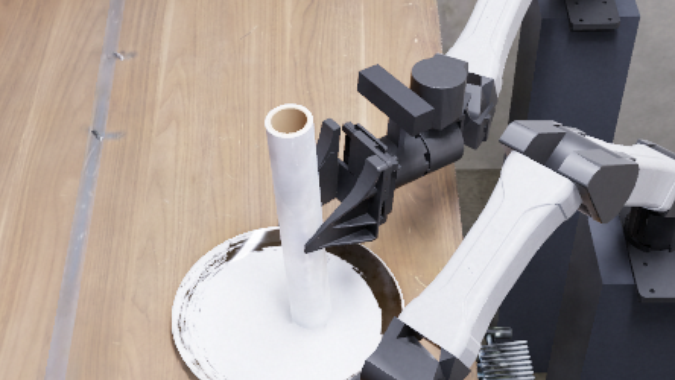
Taking depth into account, what's the distance between the white cylindrical roll seen at <300, 142> and the spot at pixel <181, 210>, in m? Number only. 0.39
Which sits closer to the camera, the white cylindrical roll seen at <300, 142> or the spot at pixel <671, 257>, in this frame? white cylindrical roll seen at <300, 142>
From this vantage point, how far off is the spot at pixel <116, 356>, in m? Number only. 1.30
In terms of distance to the camera, which is greater: the spot at pixel <402, 364> or the spot at pixel <181, 210>? spot at pixel <181, 210>
